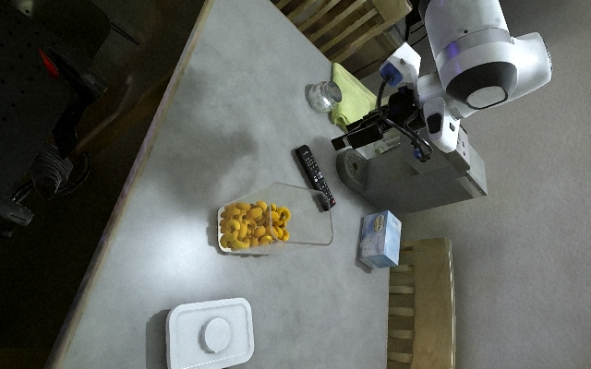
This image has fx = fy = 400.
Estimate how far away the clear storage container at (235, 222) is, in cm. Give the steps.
Actual size ≈ 21.1 cm
Opposite edges: (217, 224), (330, 211)
Size in pixels = √((330 - 217)² + (224 - 211)²) = 114 px
Depth = focal length × actual size / size in pixels = 400 × 21.1 / 114 = 74.0 cm
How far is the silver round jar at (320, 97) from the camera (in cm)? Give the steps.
Actual size ≈ 8.1 cm
Opposite edges: (314, 85), (328, 112)
Size in pixels = √((328 - 314)² + (112 - 85)²) = 30 px
Depth = focal length × actual size / size in pixels = 400 × 8.1 / 30 = 108.0 cm
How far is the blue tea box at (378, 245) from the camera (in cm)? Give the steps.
Actual size ≈ 14.7 cm
Opposite edges: (377, 268), (382, 212)
Size in pixels = √((382 - 377)² + (268 - 212)²) = 56 px
Depth = focal length × actual size / size in pixels = 400 × 14.7 / 56 = 105.0 cm
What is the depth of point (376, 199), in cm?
111.3
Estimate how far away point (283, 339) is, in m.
0.779
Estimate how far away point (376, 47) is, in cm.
183.5
